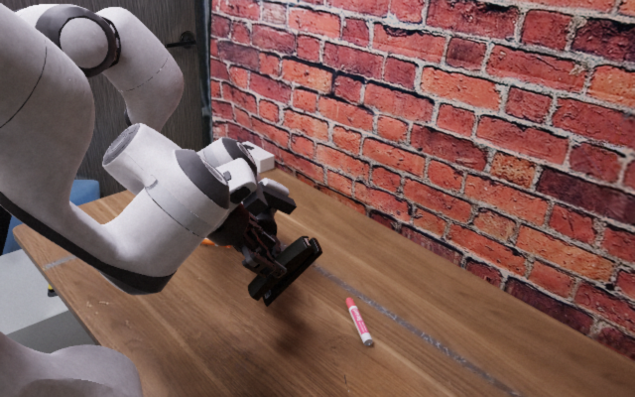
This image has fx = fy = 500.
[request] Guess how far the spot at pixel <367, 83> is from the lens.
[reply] about 47.1 inches
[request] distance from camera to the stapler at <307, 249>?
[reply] about 33.4 inches
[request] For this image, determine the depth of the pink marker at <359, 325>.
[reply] about 38.5 inches
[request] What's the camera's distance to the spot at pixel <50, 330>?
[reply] about 71.1 inches
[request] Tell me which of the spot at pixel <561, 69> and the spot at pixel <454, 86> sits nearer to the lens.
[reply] the spot at pixel <561, 69>
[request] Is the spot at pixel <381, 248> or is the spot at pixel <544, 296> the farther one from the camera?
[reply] the spot at pixel <381, 248>
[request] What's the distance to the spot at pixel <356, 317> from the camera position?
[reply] about 39.2 inches
